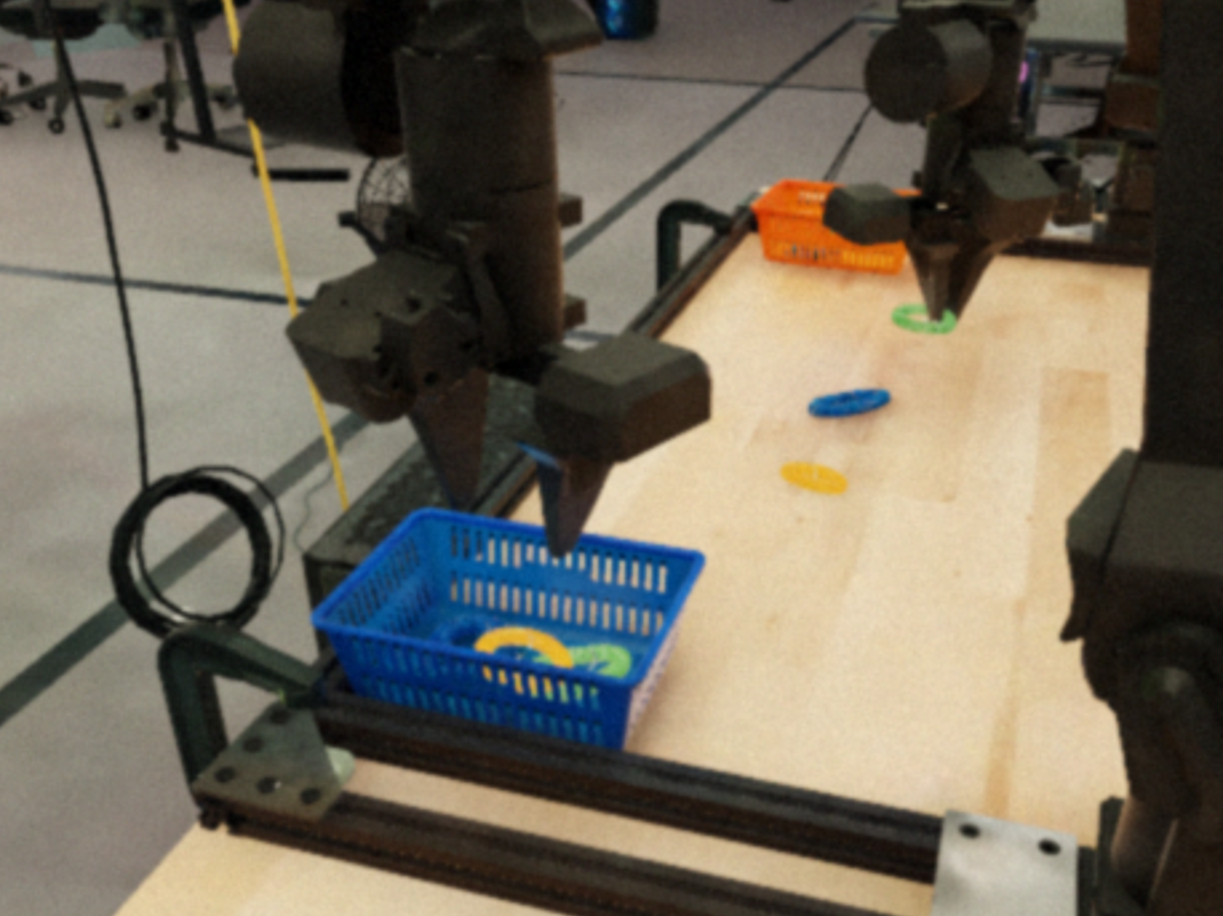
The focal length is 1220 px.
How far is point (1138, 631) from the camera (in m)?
0.350
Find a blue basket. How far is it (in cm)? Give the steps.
Pixel: (481, 698)
Endpoints: (341, 584), (672, 653)
Apparent size = sqrt((672 - 341)**2 + (653 - 584)**2) = 338 px
Physical size ~ 15.7 cm
Depth = focal length * physical size / apparent size = 1220 * 15.7 / 338 = 56.7 cm
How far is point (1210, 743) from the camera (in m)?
0.342
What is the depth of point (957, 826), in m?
0.473
